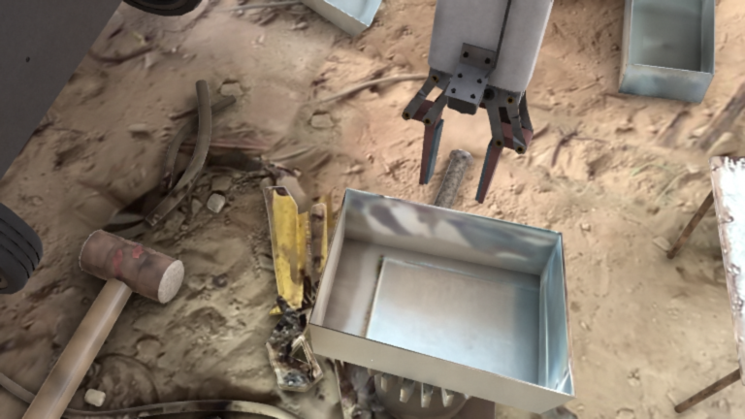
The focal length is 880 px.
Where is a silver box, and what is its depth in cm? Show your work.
Pixel: (409, 266)
Edge pixels: (325, 262), (570, 328)
Apparent size = √((570 − 325)² + (328 − 262)²) = 254 px
Real size ≈ 18.1 cm
Distance from the camera = focal length × real size / apparent size = 880 × 18.1 / 254 = 62.7 cm
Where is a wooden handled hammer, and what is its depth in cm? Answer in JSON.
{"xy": [155, 281], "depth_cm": 83.0}
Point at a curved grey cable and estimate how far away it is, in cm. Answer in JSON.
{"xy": [175, 148], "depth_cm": 94.3}
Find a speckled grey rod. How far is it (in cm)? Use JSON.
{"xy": [456, 170], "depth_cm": 90.5}
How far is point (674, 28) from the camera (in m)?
1.006
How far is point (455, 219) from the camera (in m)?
0.641
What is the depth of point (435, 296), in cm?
67.2
